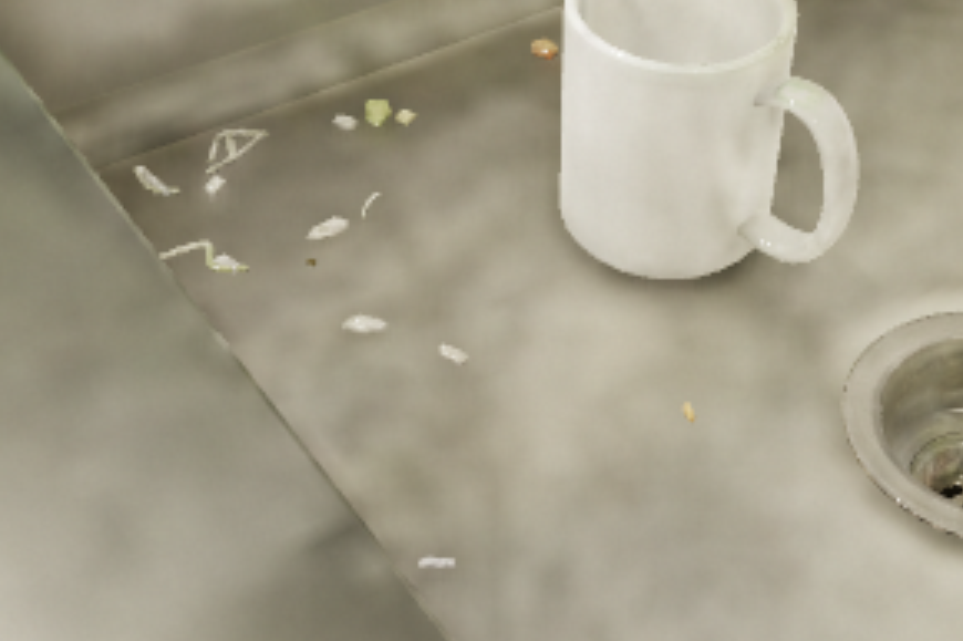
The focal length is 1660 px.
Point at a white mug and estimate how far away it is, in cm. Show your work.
Position in the image: (715, 14)
Edges: (561, 109), (839, 109)
Size in the image = 839 − 561 = 278 px
Physical size ≈ 10.4 cm
Depth = focal length × physical size / size in the image = 1660 × 10.4 / 278 = 62.1 cm
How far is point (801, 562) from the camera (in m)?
0.536
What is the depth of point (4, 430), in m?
0.337
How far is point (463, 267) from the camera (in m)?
0.630
